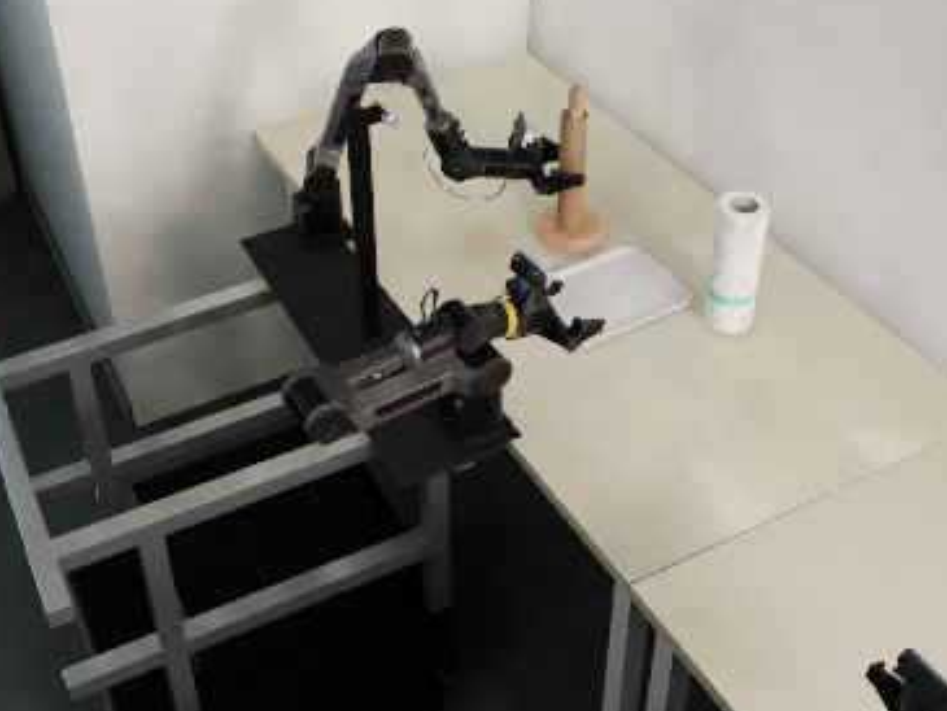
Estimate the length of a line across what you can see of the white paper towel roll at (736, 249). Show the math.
True size ≈ 25.1 cm
Edges: (725, 331), (745, 192)
Size in the image = sqrt((745 - 725)^2 + (331 - 192)^2) = 140 px
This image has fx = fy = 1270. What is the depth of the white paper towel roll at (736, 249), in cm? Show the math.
Distance from the camera = focal length * true size / size in the image = 1270 * 25.1 / 140 = 227.7 cm
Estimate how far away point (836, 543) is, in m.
1.827
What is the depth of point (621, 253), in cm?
239.5
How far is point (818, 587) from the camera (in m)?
1.767
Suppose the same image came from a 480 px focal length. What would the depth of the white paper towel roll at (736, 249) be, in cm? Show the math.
Distance from the camera = focal length * true size / size in the image = 480 * 25.1 / 140 = 86.1 cm
